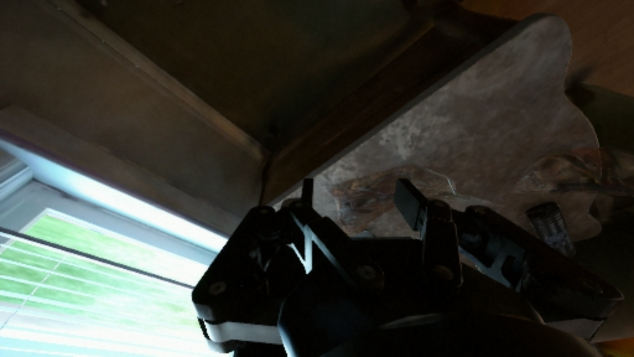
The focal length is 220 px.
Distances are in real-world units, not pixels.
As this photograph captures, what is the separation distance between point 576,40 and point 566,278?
1.082 m

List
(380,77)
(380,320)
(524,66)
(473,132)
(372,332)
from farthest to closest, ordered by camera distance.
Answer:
(380,77) > (473,132) > (524,66) > (380,320) > (372,332)

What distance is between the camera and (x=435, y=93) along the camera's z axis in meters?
0.272

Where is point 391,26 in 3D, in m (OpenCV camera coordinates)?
(0.235, -0.475, 0.680)

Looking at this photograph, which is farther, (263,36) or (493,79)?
(263,36)

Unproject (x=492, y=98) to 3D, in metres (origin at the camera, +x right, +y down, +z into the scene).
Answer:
(0.222, -0.101, 0.275)

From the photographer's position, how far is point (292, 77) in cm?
78.7

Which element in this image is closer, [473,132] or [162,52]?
[473,132]

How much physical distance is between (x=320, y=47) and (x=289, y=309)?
80.9 cm

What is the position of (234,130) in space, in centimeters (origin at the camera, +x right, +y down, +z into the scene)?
(-34.5, -20.0, 90.9)

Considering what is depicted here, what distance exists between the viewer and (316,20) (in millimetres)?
673

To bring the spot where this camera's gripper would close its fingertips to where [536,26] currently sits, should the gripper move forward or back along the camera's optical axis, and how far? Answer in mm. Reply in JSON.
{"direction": "forward", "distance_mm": 52}

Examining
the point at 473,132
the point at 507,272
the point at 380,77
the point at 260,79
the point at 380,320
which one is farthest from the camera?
the point at 260,79

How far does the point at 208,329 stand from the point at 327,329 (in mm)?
40

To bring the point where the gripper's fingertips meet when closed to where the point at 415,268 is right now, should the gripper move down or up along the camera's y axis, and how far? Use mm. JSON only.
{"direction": "down", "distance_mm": 27}

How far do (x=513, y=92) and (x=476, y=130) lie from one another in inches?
2.26

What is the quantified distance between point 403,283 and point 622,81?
1.330 meters

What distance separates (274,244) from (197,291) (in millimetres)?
50

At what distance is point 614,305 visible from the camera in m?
0.069

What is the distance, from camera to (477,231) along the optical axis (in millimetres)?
114

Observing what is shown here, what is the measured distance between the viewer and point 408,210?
5.71 inches

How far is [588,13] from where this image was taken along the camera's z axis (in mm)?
650

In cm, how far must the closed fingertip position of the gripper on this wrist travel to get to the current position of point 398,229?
34.8

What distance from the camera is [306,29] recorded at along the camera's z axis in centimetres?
68.8

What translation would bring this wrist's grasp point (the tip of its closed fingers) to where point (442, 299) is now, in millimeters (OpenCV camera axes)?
(12, 32, -102)

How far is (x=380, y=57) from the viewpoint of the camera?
73.9 cm

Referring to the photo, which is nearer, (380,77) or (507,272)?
(507,272)
